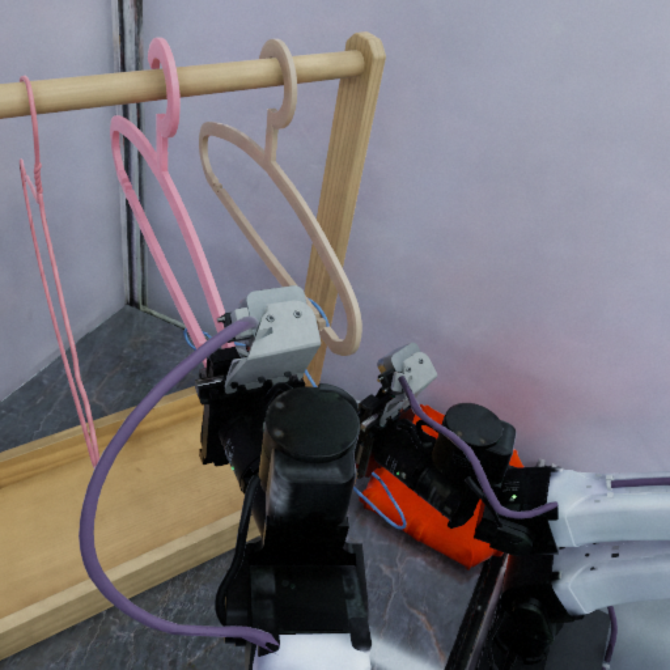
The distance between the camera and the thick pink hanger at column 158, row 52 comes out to 59.9 cm.
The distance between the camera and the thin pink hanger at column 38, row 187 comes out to 59.9 cm.
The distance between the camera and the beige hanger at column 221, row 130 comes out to 83.5 cm.
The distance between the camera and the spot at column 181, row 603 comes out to 86.4 cm.
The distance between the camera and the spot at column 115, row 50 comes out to 102.0 cm.
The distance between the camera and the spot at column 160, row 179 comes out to 66.9 cm.
